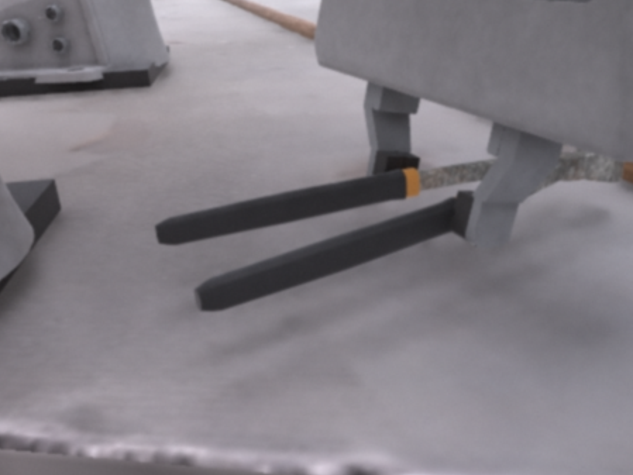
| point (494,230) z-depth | 23.6 centimetres |
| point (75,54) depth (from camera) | 64.7 centimetres |
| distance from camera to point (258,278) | 20.8 centimetres |
